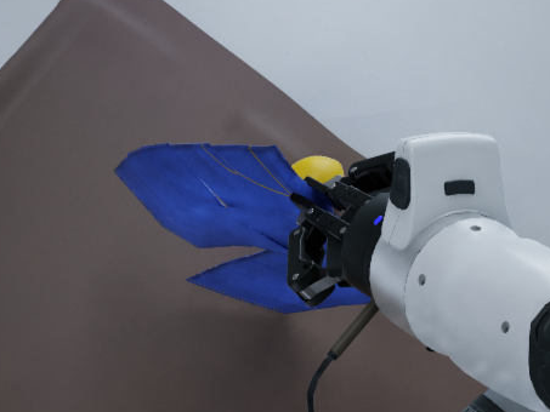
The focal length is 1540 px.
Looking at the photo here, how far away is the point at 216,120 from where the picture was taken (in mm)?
1790

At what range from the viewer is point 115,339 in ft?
5.656

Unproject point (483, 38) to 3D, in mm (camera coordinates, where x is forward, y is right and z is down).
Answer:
(1831, 250, -201)

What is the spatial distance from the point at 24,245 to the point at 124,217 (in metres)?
0.116

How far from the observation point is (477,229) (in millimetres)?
914

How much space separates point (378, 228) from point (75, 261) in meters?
0.822

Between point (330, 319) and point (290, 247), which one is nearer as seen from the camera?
point (290, 247)

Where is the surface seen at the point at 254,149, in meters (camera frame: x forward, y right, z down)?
(1.140, -0.015, -0.042)

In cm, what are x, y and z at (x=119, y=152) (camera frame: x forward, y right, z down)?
(177.5, -17.9, -6.2)

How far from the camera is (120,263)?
68.68 inches

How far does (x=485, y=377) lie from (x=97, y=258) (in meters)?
0.944

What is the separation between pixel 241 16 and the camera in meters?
1.823

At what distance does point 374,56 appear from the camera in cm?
181.9

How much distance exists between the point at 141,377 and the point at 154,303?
85 millimetres

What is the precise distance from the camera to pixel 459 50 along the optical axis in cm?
182.6

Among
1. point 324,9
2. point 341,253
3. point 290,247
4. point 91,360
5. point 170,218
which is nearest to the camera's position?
point 341,253

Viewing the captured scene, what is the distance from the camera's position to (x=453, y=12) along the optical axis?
1.837m

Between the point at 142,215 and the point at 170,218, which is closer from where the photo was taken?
the point at 170,218

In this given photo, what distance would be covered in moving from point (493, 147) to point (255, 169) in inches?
10.56

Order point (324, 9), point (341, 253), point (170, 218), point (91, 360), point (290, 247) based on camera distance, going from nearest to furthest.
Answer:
point (341, 253) < point (290, 247) < point (170, 218) < point (91, 360) < point (324, 9)

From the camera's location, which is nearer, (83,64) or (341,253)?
(341,253)

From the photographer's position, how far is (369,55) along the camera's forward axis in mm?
1819

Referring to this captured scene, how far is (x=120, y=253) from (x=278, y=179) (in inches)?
24.72
